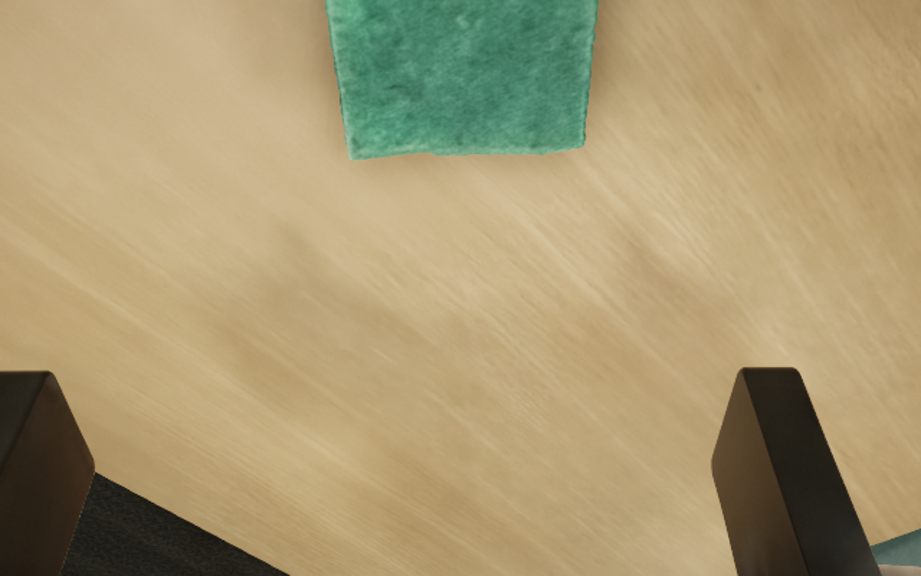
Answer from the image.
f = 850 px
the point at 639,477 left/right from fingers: 3.1 in right
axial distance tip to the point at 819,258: 4.5 in
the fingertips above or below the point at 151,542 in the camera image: above
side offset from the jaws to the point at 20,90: 4.3 in left
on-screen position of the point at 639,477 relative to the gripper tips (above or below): below
